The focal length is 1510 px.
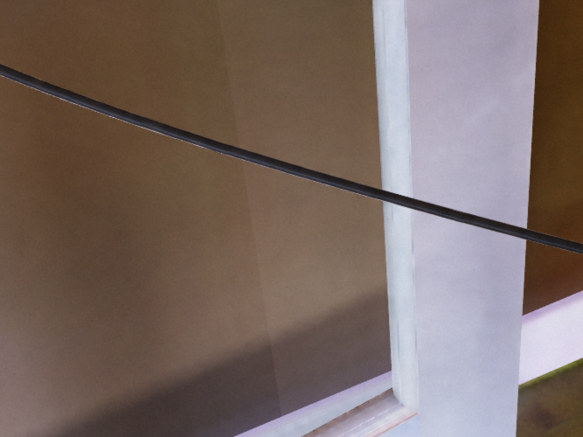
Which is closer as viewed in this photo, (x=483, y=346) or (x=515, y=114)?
(x=515, y=114)

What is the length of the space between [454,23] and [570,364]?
2.285ft

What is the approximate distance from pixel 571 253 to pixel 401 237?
417 mm

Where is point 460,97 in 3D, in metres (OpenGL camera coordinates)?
(0.110, 0.079, -0.980)

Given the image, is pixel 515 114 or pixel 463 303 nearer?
pixel 515 114

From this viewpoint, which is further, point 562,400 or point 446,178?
point 562,400

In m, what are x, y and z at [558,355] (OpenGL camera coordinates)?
(0.268, -0.138, -1.519)

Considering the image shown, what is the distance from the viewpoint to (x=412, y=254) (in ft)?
3.51

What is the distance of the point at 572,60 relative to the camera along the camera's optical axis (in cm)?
123.6

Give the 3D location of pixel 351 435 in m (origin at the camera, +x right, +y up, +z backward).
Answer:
(0.048, -0.173, -1.198)

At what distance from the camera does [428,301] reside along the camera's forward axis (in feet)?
3.66

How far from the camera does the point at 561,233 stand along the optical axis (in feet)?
4.59

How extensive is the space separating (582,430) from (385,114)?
0.63m

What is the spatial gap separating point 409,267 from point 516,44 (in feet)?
0.63

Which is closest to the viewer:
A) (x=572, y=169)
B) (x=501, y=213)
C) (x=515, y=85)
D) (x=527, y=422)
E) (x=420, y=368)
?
(x=515, y=85)

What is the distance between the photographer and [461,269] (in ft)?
3.65

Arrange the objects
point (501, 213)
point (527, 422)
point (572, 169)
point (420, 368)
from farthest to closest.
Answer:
point (527, 422)
point (572, 169)
point (420, 368)
point (501, 213)

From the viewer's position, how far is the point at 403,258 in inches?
42.22

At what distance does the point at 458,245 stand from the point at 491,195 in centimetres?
4.6

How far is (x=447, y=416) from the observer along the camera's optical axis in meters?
1.24

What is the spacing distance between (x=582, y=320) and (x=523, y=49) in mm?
569

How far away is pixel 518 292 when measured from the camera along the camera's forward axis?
3.854 feet

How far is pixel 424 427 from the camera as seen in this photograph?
123.4cm
